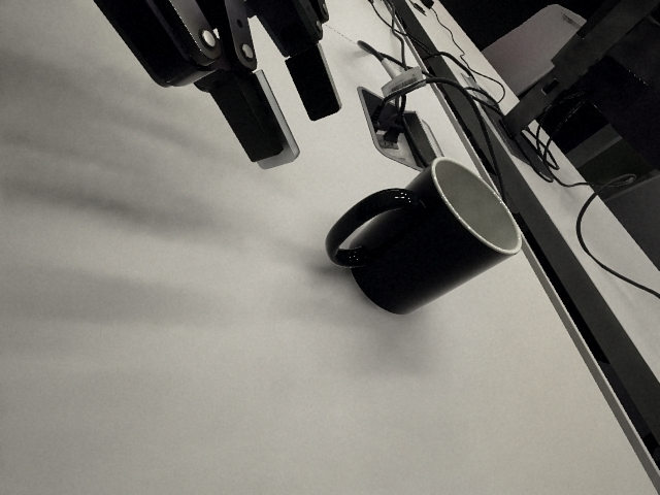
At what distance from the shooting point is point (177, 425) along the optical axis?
0.455 ft

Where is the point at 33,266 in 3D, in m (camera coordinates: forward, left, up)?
(0.143, 0.138, -0.009)

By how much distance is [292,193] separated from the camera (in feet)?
0.862

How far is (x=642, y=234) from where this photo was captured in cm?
120.8

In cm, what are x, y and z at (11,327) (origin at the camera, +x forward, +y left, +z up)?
(12.8, 13.3, -3.3)

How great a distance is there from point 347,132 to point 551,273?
3.701 ft

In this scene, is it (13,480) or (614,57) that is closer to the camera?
(13,480)

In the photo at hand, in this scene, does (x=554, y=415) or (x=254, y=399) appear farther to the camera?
(x=554, y=415)

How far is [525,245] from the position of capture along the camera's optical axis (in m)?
0.455

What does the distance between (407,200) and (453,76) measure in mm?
884

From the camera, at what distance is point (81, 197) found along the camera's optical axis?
0.171 m

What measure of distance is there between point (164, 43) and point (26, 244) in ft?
0.408

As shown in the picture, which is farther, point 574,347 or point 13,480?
point 574,347

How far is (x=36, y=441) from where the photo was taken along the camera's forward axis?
115 millimetres

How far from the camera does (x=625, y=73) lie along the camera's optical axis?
0.654 metres

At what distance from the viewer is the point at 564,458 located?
25.9 cm

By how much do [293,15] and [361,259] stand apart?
152 mm
